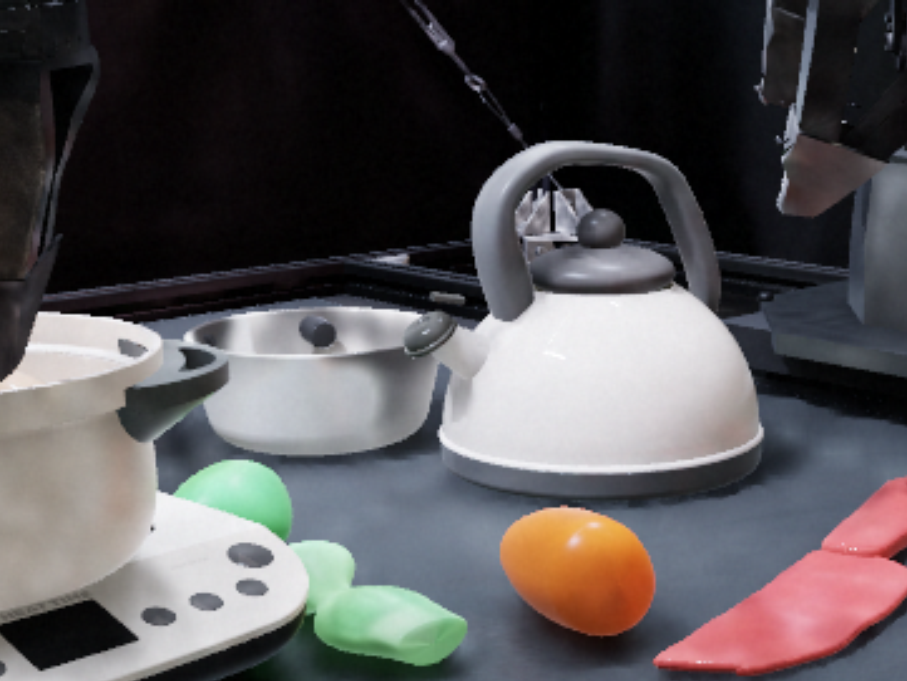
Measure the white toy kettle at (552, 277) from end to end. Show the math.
Real size ≈ 12.9 cm
Edge pixels: (517, 156), (618, 502)
Apparent size = √((618 − 517)² + (502 − 156)²) = 360 px
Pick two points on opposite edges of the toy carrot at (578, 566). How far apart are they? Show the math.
Real size ≈ 3.3 cm
Edge pixels: (552, 620), (604, 515)
Apparent size = √((604 − 552)² + (620 − 515)²) = 117 px
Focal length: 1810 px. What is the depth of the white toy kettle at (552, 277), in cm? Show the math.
Distance from the camera = focal length × real size ÷ apparent size = 1810 × 12.9 ÷ 360 = 64.9 cm
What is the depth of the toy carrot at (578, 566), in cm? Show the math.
Distance from the camera = focal length × real size ÷ apparent size = 1810 × 3.3 ÷ 117 = 51.1 cm
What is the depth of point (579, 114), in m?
1.184
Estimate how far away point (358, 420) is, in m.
0.697
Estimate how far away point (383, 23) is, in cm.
109.1
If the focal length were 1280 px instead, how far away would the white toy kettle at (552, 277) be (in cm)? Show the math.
Distance from the camera = focal length × real size ÷ apparent size = 1280 × 12.9 ÷ 360 = 45.9 cm
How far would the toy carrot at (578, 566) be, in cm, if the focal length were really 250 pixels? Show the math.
Distance from the camera = focal length × real size ÷ apparent size = 250 × 3.3 ÷ 117 = 7.1 cm
